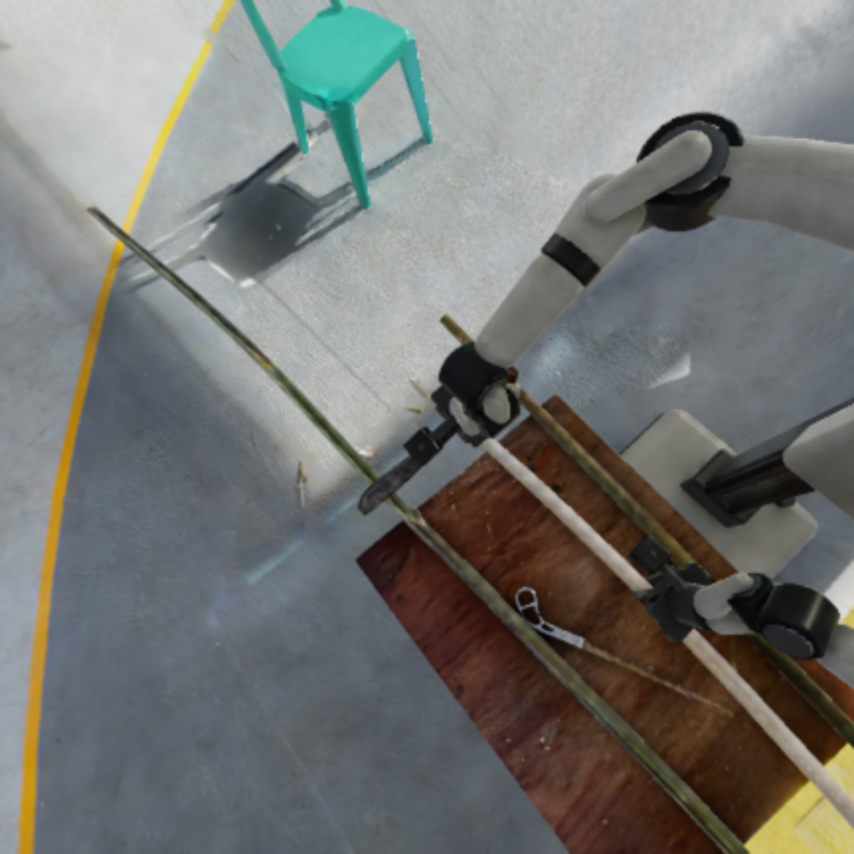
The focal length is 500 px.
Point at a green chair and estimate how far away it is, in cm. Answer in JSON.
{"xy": [323, 68], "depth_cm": 170.6}
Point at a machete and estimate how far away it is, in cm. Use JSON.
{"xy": [374, 493], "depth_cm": 86.5}
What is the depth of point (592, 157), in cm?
195.9
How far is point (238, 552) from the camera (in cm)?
166.1
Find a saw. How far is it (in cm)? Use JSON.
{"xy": [716, 708], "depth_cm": 78.3}
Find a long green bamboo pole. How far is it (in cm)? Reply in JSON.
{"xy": [696, 813], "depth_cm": 72.5}
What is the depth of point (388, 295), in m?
1.886
